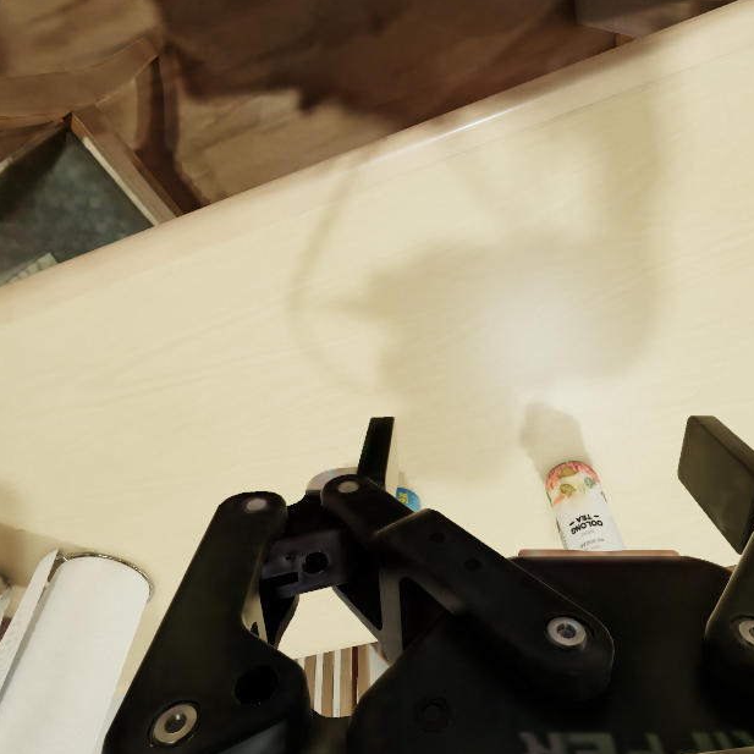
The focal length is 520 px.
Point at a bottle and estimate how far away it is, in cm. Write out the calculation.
Pixel: (578, 519)
Edges: (556, 521), (607, 501)
Apparent span = sqrt((607 - 556)^2 + (521 - 501)^2) = 55 px
Real span ≈ 6.4 cm
Depth = focal length * real span / apparent span = 520 * 6.4 / 55 = 60.5 cm
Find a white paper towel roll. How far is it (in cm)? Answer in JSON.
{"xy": [49, 705], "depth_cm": 58.4}
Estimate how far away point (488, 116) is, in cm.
40.5
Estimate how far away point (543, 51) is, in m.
1.019
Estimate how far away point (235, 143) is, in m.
1.096
